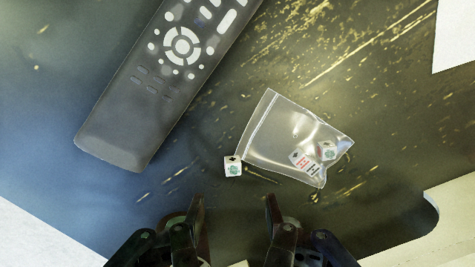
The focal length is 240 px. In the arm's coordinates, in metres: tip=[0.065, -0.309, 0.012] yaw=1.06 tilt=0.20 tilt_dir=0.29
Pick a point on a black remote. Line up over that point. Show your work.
Black remote: pixel (182, 65)
Spot straight below the gripper: (228, 165)
Error right in the image: about -0.034 m
Error up in the image: about 0.100 m
Image right, in the arm's axes = (cos(yaw), sin(yaw)) = (cos(1.06), sin(1.06)) = (0.489, 0.872)
Image up, in the arm's axes = (-sin(yaw), cos(yaw)) = (-0.872, 0.489)
Move = error right * image right + error up * image up = -0.034 * (0.489, 0.872) + 0.100 * (-0.872, 0.489) = (-0.104, 0.019) m
Target = tip + move = (0.065, -0.309) + (-0.104, 0.019) = (-0.039, -0.290) m
Distance to move = sqrt((-0.104)^2 + 0.019^2) = 0.106 m
Already lined up (within 0.02 m)? 0.106 >= 0.02, so no
